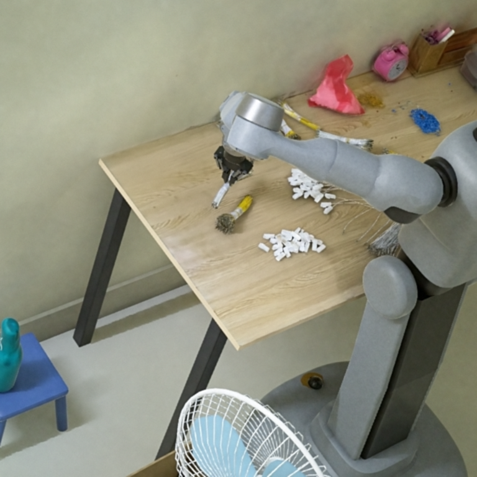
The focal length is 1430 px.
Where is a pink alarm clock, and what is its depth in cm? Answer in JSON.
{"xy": [389, 61], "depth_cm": 381.9}
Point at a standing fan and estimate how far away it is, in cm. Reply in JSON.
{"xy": [225, 452], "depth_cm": 260.4}
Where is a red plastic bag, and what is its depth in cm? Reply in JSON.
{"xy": [336, 71], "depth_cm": 371.9}
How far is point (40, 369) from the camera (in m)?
3.700
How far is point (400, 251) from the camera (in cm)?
323.7
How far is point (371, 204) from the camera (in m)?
2.856
